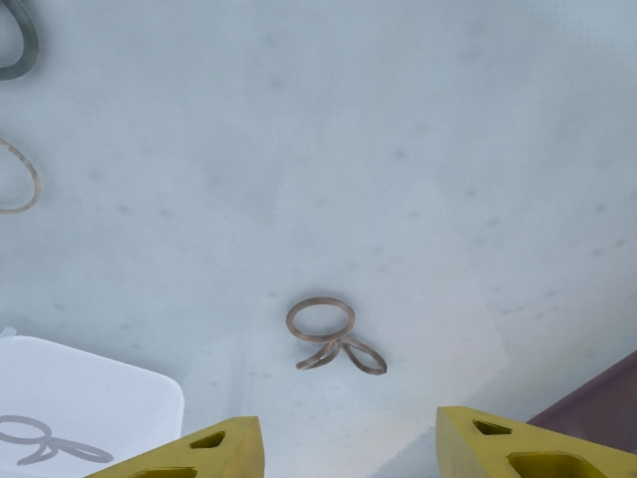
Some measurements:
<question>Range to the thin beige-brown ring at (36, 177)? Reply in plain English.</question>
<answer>85 mm, roughly.</answer>
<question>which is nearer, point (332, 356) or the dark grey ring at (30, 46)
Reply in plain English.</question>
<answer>I'd say the dark grey ring at (30, 46).</answer>
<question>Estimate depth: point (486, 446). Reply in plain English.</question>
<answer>67 mm.</answer>
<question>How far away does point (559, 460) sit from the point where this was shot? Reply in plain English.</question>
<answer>I'd estimate 65 mm.</answer>
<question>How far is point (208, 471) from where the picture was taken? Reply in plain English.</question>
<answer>About 65 mm.</answer>
